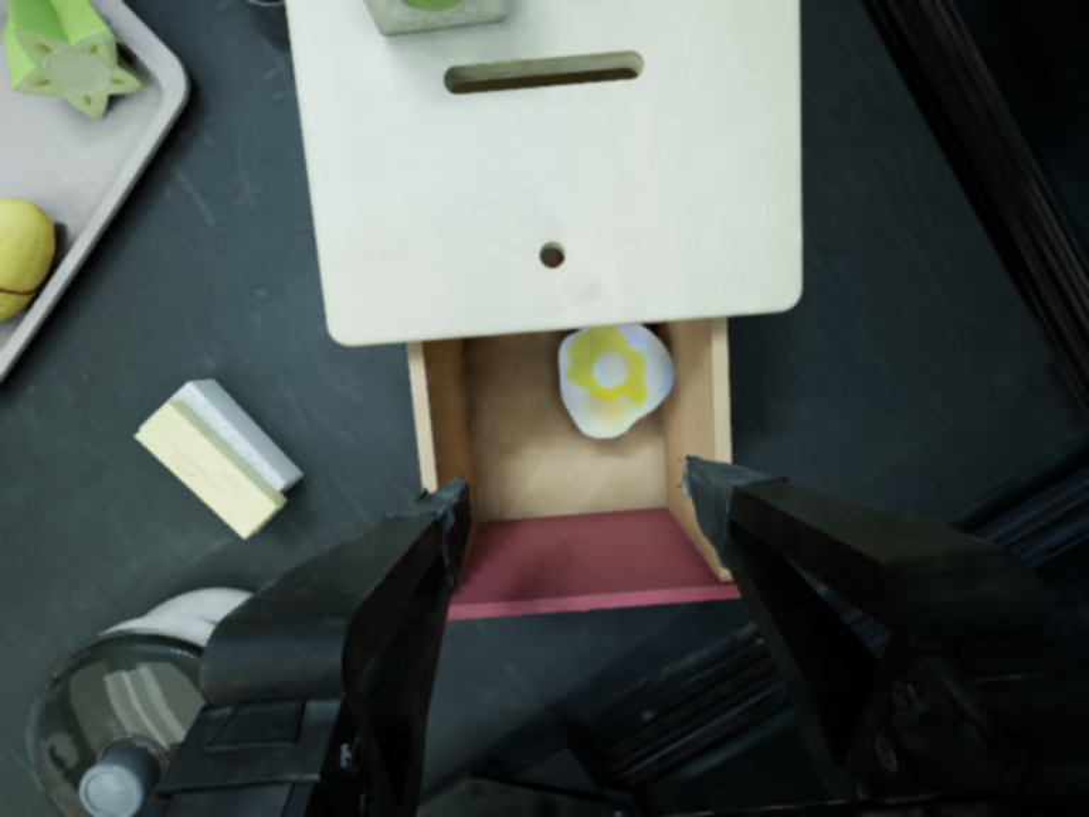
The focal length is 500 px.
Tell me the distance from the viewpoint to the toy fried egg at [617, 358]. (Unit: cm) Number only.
22.9
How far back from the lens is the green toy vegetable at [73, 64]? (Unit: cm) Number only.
22.5
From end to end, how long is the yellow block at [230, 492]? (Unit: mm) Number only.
74
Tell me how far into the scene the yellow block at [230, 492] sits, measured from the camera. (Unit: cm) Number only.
24.9
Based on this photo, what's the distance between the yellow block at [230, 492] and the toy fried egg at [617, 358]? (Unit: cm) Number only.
20.1
